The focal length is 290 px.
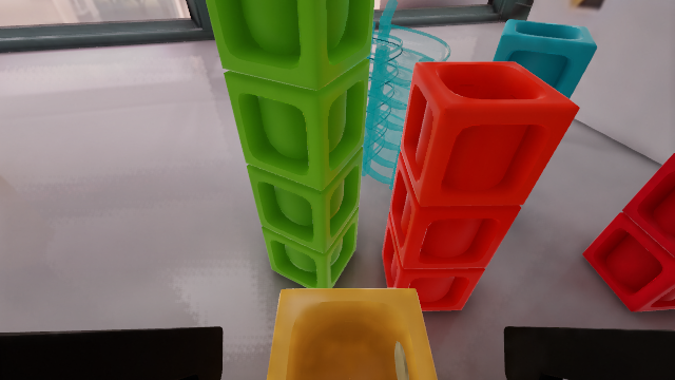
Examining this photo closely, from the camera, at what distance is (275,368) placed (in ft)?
0.250

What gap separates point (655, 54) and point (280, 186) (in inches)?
15.12

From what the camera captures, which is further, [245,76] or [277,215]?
[277,215]

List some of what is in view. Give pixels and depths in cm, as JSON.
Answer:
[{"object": "green cube", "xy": [301, 150], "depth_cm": 12.6}, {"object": "red cube", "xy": [642, 289], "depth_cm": 17.2}, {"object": "orange-red cube", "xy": [447, 230], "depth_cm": 13.5}]

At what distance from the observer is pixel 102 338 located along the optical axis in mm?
43

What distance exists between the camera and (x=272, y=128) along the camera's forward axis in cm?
12.3

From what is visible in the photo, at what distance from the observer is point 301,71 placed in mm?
95

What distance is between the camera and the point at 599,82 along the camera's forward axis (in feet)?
1.089

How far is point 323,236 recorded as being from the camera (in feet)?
0.482

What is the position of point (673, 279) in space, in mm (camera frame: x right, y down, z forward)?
(179, 47, 157)

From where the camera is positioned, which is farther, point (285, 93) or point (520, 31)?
point (520, 31)

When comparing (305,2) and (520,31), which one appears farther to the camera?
(520,31)

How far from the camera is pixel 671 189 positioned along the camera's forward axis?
162mm

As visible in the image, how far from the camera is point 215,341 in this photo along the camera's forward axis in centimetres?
7.9

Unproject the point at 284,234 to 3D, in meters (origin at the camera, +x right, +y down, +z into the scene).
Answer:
(-0.030, 0.025, 0.163)

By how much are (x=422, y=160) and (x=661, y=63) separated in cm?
33.0

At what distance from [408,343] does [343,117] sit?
0.089 m

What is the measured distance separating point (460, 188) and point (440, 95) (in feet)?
0.131
